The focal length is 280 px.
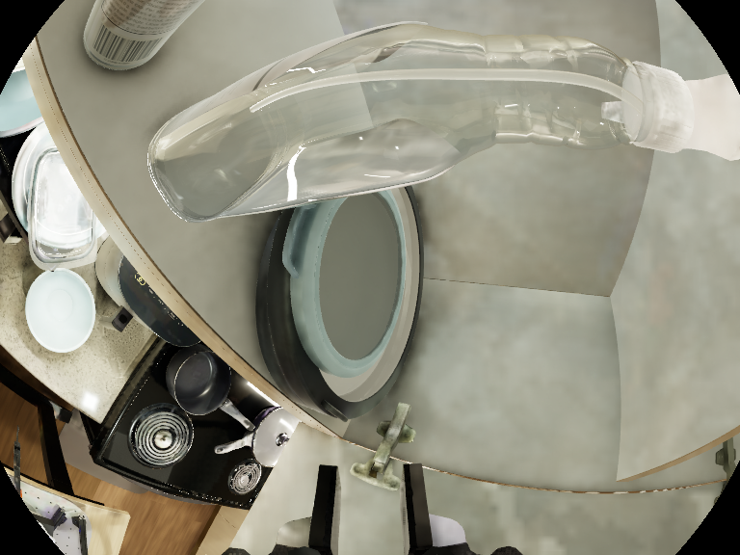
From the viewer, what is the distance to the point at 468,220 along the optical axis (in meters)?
0.380

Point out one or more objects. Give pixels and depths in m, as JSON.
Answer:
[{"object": "small light blue bowl", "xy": [63, 321], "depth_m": 0.383}, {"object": "frying pan", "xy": [248, 436], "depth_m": 0.828}, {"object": "clear spray bottle", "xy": [483, 91], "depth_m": 0.064}, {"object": "black pot", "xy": [191, 374], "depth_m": 0.687}, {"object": "lid", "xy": [346, 287], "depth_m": 0.218}]

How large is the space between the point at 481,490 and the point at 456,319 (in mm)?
253

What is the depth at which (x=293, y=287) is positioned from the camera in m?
0.175

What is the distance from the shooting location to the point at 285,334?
0.593 feet

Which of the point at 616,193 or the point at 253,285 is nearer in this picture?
the point at 253,285

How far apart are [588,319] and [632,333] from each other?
0.297 feet

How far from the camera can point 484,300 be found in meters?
0.431

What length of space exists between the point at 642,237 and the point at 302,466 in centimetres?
52.7

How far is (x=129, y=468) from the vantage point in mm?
465

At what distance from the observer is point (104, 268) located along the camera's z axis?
0.404 metres

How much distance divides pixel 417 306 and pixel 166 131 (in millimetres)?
379

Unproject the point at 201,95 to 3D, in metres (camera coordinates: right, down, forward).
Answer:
(-0.107, -0.115, 0.133)

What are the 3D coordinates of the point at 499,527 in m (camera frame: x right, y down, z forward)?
(0.135, 0.261, 0.193)

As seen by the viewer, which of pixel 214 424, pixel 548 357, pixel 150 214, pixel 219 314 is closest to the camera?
pixel 150 214

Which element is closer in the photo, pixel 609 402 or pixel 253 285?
pixel 253 285

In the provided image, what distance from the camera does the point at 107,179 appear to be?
94 millimetres

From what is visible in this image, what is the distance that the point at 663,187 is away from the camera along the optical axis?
0.179 metres
